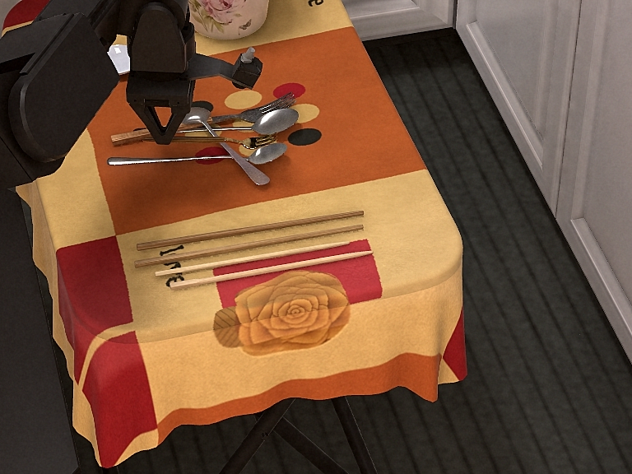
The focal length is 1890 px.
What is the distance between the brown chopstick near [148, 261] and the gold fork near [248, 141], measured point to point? 0.19 meters
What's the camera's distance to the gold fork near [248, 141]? 2.06 meters
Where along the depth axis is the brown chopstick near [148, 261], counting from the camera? 1.96 meters
